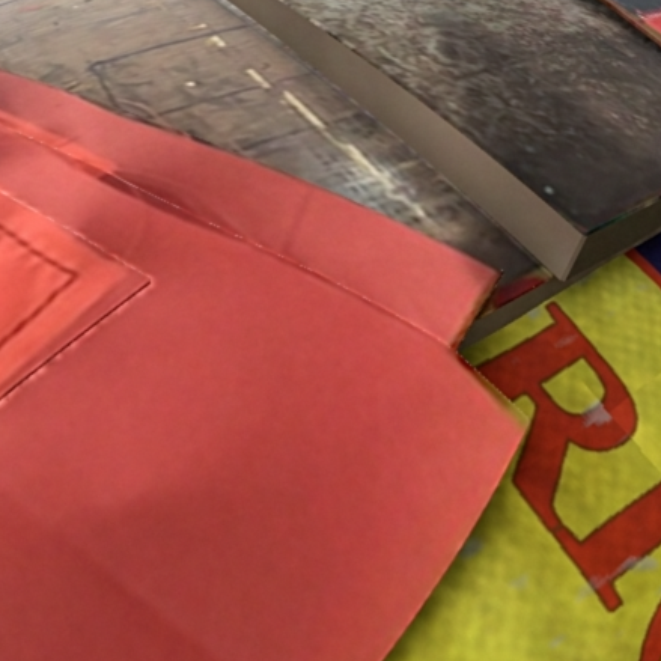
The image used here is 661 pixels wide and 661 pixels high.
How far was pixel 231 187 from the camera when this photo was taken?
0.15 metres

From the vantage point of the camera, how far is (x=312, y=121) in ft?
0.58

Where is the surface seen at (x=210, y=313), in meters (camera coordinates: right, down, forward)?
(-0.022, -0.003, 0.125)

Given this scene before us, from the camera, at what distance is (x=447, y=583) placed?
11.7 centimetres

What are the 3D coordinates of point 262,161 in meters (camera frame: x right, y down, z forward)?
(-0.016, -0.041, 0.164)

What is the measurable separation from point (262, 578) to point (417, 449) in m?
0.04

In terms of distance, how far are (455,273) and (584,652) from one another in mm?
79

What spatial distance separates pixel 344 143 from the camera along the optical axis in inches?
6.81

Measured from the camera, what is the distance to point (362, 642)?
10.0 centimetres

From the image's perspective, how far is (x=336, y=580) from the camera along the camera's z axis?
0.10 metres

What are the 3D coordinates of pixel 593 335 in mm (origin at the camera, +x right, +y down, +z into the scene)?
(62, 1, 156)

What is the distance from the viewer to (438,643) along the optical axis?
11.0cm

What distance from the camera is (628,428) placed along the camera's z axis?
14.2 cm

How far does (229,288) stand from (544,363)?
0.07 m

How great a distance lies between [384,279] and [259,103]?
2.89 inches

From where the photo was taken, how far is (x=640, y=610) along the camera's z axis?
0.386ft
